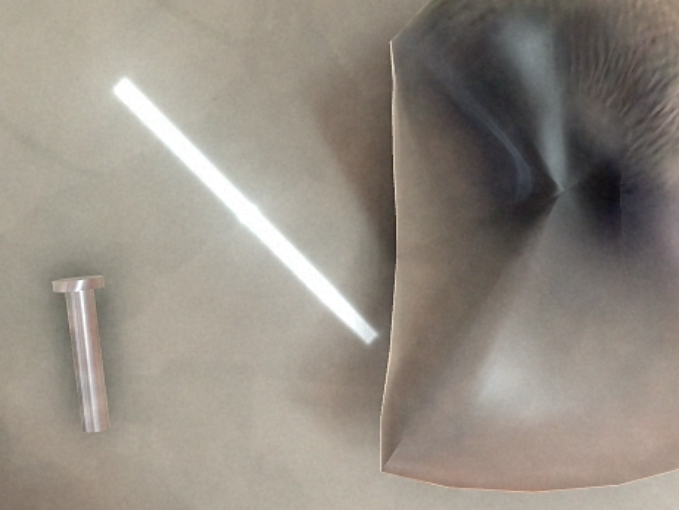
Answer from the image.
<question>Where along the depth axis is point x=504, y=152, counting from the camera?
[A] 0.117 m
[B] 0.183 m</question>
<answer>[A] 0.117 m</answer>
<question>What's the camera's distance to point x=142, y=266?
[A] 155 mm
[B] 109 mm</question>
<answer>[A] 155 mm</answer>
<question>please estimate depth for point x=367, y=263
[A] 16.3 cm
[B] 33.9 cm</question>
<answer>[A] 16.3 cm</answer>
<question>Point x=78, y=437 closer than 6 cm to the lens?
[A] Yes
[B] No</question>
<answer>[B] No</answer>
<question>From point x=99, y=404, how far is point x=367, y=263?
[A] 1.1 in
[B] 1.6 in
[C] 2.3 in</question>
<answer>[C] 2.3 in</answer>
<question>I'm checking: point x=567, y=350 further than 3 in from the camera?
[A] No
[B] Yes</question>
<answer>[B] Yes</answer>
